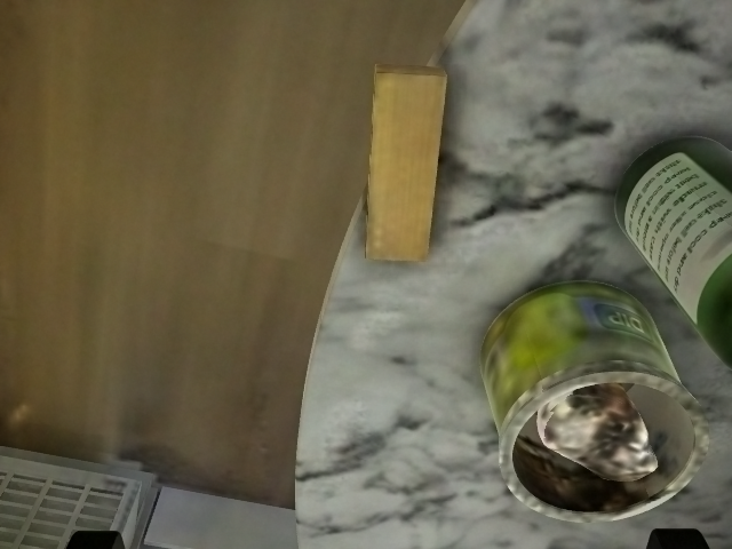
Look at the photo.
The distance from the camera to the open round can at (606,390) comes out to 25.9 cm.
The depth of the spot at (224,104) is 100.2 cm.
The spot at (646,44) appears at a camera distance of 24.1 cm.
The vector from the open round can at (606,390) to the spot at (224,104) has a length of 85.9 cm.
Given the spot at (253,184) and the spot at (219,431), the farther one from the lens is the spot at (219,431).
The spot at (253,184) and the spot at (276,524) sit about 75.3 cm from each other.
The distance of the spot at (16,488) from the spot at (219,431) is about 36.5 cm.
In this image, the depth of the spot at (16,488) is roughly 115.5 cm.
